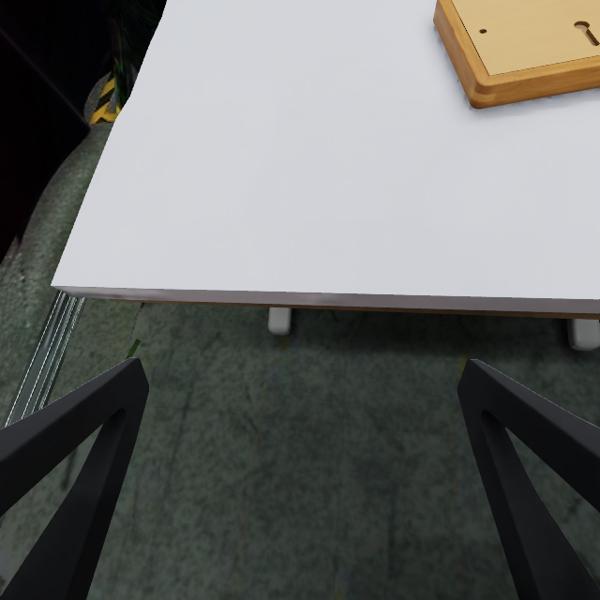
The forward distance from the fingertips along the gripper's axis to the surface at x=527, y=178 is 162 millimetres.
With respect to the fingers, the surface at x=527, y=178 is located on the right.
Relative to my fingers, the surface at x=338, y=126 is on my right.
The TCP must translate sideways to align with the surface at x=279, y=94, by 20 millimetres to the left.
